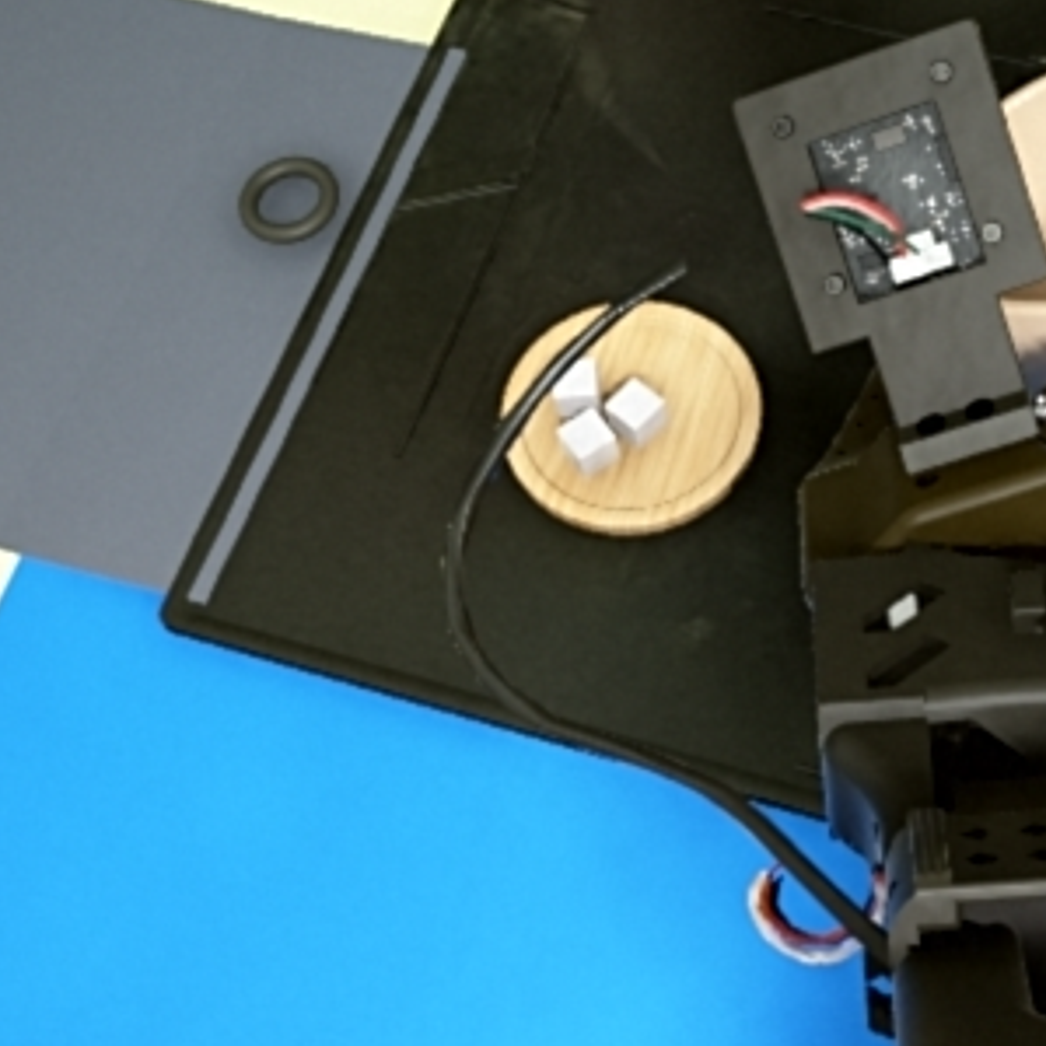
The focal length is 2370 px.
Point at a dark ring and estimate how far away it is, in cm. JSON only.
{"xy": [281, 169], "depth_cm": 60.0}
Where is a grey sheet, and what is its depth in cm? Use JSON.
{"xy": [40, 281], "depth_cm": 59.7}
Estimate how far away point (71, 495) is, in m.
0.57
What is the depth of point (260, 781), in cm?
53.4
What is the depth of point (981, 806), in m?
0.35
